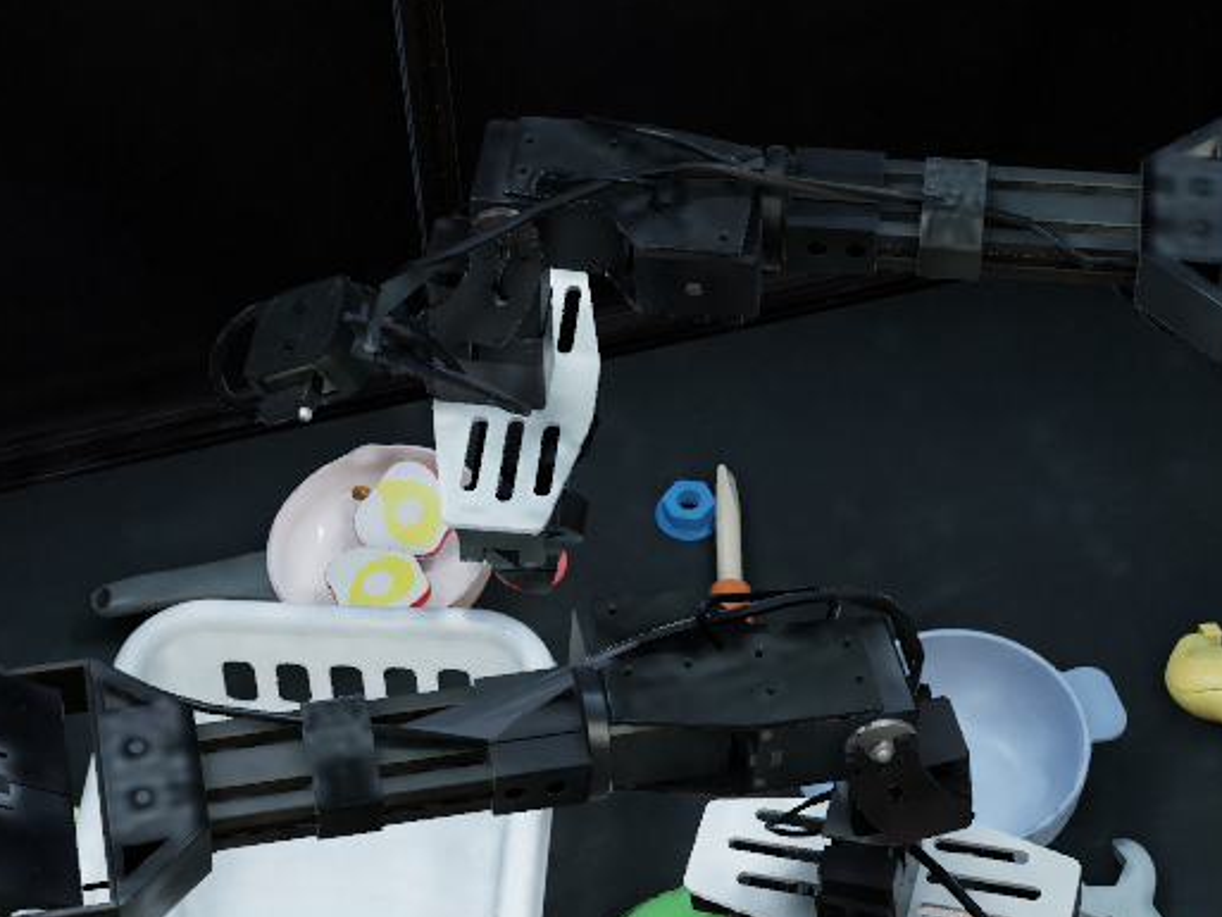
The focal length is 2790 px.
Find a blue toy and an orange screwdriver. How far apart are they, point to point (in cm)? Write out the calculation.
Blue toy: at (675, 513), depth ≈ 141.9 cm
Orange screwdriver: at (722, 506), depth ≈ 141.8 cm
Difference in the image plane ≈ 2.4 cm
Depth difference = 141.9 − 141.8 = 0.1 cm
Total distance = √(difference in the image plane² + depth difference²) = √(2.4² + 0.1²) = 2.4 cm
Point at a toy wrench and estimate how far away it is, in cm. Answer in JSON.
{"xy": [1108, 901], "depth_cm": 126.6}
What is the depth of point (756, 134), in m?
1.452
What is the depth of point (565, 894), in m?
1.288
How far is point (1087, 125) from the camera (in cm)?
151.4
